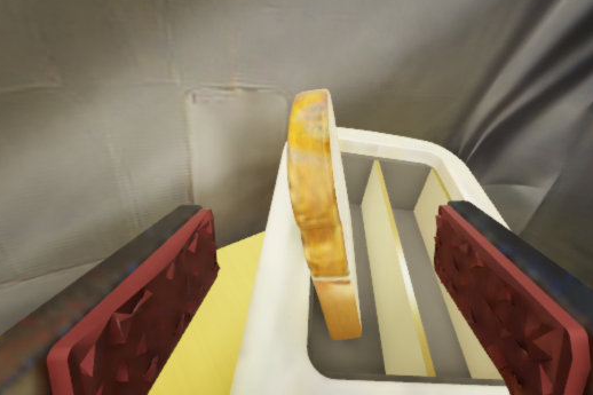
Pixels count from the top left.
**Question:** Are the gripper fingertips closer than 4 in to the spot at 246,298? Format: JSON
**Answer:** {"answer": false}

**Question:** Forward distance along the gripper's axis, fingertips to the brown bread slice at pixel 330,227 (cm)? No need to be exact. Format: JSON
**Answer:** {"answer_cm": 4}

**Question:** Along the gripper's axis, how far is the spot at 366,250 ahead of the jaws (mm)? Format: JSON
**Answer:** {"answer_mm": 117}

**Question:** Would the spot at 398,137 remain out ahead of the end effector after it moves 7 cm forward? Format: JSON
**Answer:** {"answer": true}

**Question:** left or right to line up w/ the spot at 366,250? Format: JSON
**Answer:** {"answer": "right"}

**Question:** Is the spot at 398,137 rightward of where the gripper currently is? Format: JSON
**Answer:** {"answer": true}

